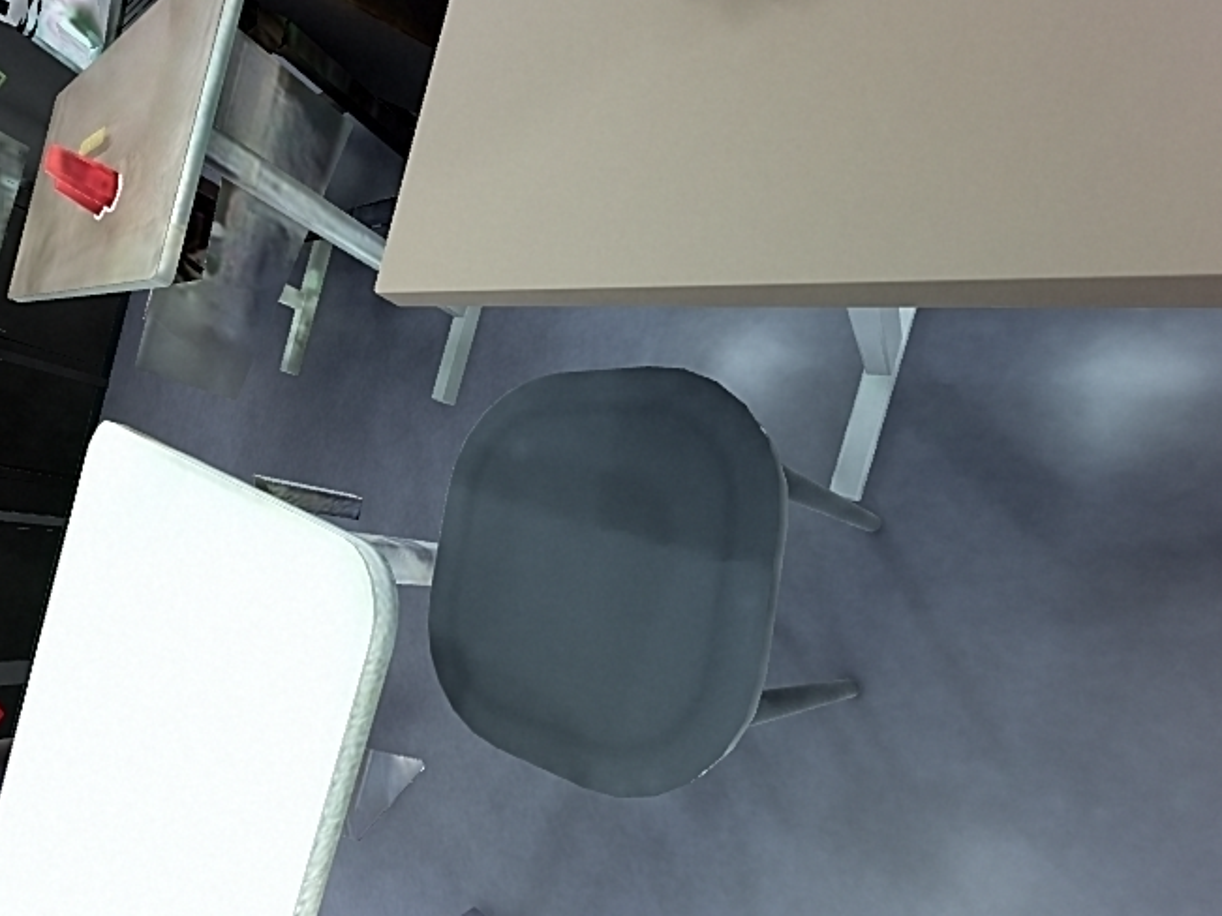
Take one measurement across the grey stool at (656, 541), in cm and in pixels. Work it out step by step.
Actual span ≈ 30.4 cm
Edge pixels: (624, 797), (678, 368)
Span in the image = √((678 − 624)² + (797 − 368)²) = 432 px
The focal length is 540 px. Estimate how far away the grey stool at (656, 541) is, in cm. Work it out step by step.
Distance from the camera = focal length × actual span / span in the image = 540 × 30.4 / 432 = 38.0 cm
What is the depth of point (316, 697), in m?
0.328
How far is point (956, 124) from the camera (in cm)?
16.4
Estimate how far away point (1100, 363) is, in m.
0.798
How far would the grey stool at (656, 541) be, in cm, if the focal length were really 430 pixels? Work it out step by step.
Distance from the camera = focal length × actual span / span in the image = 430 × 30.4 / 432 = 30.3 cm
